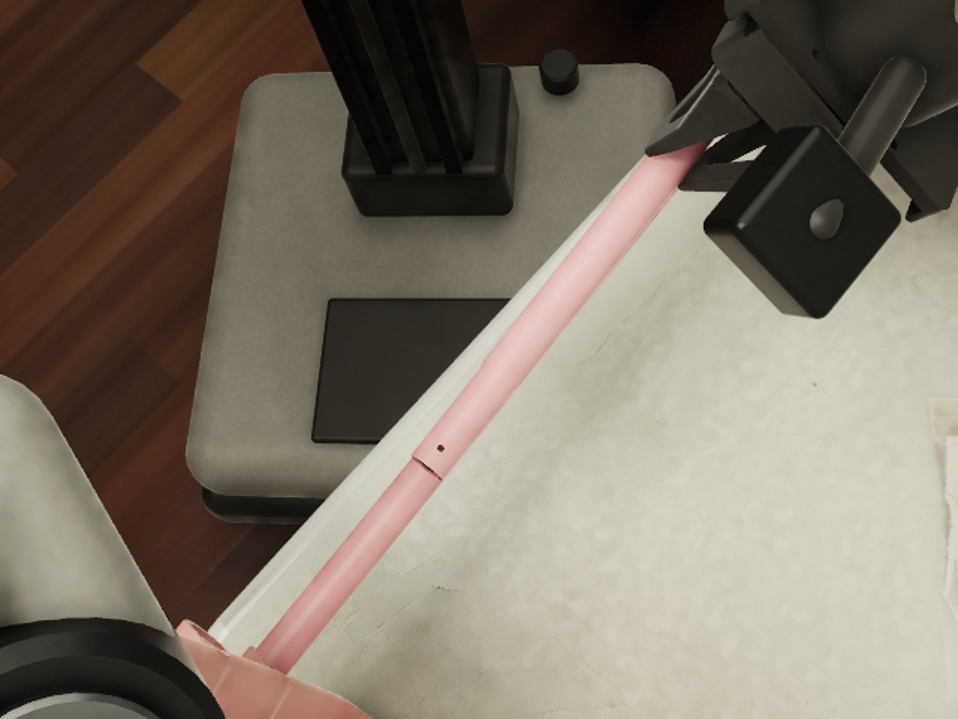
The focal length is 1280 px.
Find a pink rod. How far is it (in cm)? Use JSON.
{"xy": [442, 456], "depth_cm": 46.4}
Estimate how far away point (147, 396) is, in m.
1.478
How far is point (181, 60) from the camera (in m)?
1.654
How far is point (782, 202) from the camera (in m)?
0.360
